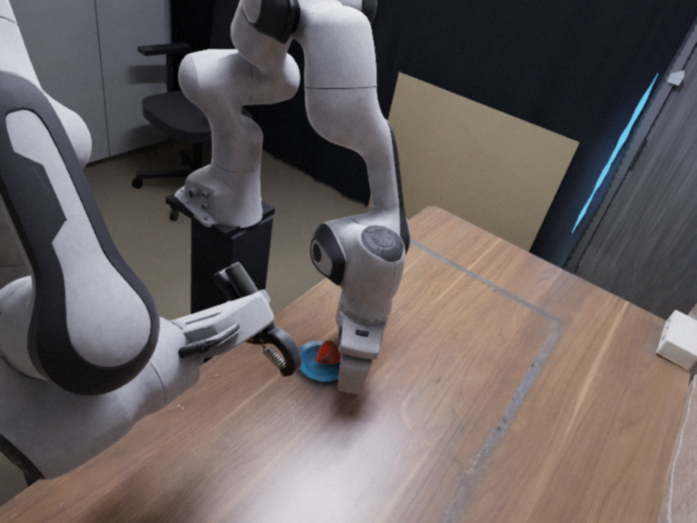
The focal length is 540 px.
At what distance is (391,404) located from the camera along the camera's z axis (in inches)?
37.49

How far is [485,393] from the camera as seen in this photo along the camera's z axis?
3.319 ft

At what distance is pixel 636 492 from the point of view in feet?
2.940

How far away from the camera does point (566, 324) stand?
4.005 ft

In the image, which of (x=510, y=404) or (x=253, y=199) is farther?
(x=253, y=199)

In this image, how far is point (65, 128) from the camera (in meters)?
0.752

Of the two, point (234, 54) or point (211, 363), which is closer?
point (211, 363)

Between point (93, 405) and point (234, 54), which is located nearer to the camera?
point (93, 405)

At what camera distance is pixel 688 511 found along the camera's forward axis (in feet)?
2.481

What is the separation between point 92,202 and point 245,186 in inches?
31.85

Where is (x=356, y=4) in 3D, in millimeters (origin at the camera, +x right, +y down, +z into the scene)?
(12, -398, 838)

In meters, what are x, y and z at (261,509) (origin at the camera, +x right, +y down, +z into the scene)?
(-0.122, 0.350, 0.763)

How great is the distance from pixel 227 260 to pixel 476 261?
0.614 m

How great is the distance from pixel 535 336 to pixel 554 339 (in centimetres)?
4.3

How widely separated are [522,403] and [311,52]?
0.717 meters

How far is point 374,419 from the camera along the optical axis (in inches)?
36.26

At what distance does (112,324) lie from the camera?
0.415 metres
